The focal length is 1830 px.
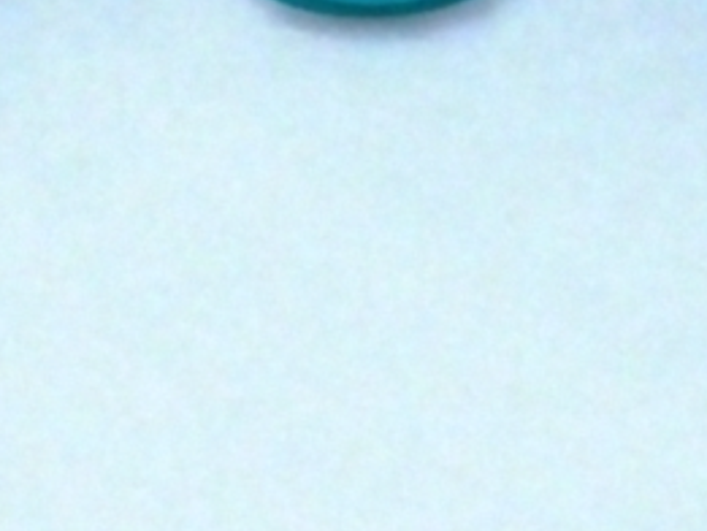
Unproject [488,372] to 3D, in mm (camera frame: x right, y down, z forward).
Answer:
(10, 8, 134)

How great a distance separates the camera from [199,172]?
0.157 m

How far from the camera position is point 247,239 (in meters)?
0.149

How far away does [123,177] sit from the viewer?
0.516 feet

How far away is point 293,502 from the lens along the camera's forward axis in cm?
12.5

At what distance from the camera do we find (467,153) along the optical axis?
15.7cm

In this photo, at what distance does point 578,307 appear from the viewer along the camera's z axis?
0.140 m

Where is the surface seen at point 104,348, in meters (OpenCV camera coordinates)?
(-0.019, 0.006, 0.139)

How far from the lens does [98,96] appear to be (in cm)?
16.8

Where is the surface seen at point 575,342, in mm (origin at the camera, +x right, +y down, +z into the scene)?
(17, 6, 136)

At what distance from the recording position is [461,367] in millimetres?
135

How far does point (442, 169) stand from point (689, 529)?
46 millimetres

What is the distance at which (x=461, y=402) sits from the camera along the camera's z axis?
132 millimetres
